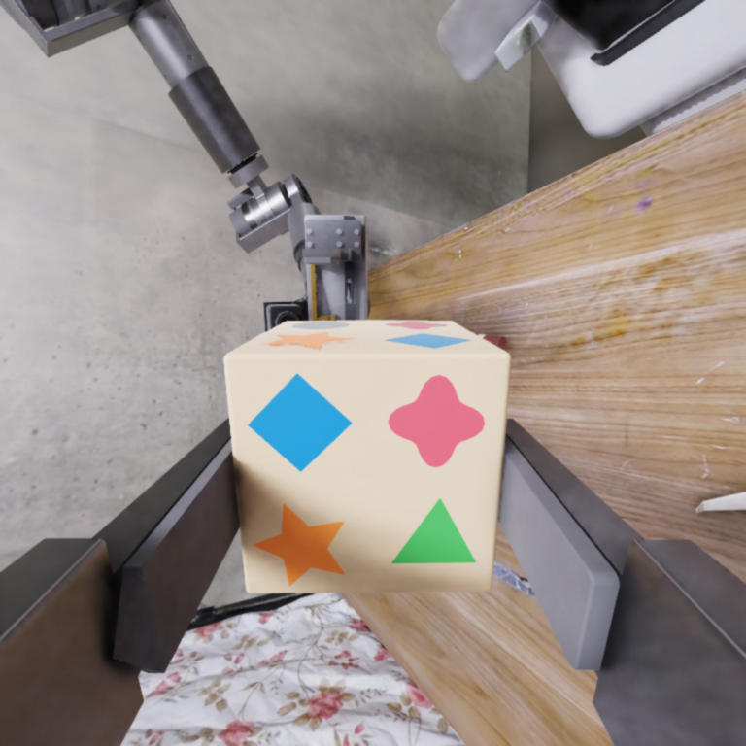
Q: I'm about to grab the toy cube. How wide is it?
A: Approx. 4.8 centimeters
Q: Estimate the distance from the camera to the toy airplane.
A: Approx. 26.8 centimeters
